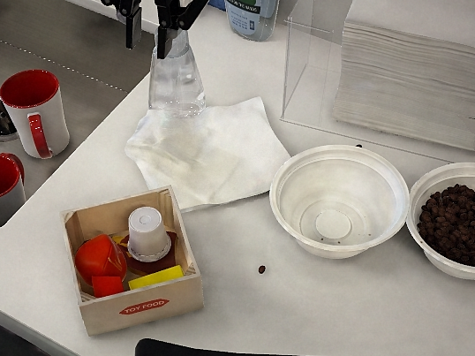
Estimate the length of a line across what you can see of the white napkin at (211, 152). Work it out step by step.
Actual size ≈ 17.9 cm
Edge pixels: (137, 166), (279, 141)
Size in the image = sqrt((279 - 137)^2 + (166 - 141)^2) = 144 px
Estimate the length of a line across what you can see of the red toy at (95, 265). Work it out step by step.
Actual size ≈ 5.5 cm
Edge pixels: (80, 275), (121, 251)
Size in the image = sqrt((121 - 80)^2 + (275 - 251)^2) = 48 px
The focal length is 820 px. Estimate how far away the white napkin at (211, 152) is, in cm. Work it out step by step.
Depth = focal length * actual size / size in the image = 820 * 17.9 / 144 = 101.9 cm
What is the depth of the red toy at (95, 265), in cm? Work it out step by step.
Depth = focal length * actual size / size in the image = 820 * 5.5 / 48 = 94.0 cm
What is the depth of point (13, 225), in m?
0.991
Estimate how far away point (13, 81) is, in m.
1.243
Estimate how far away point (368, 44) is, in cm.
94.2
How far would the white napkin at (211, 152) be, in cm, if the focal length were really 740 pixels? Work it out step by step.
Depth = focal length * actual size / size in the image = 740 * 17.9 / 144 = 92.0 cm
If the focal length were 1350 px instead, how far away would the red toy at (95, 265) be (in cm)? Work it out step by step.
Depth = focal length * actual size / size in the image = 1350 * 5.5 / 48 = 154.7 cm
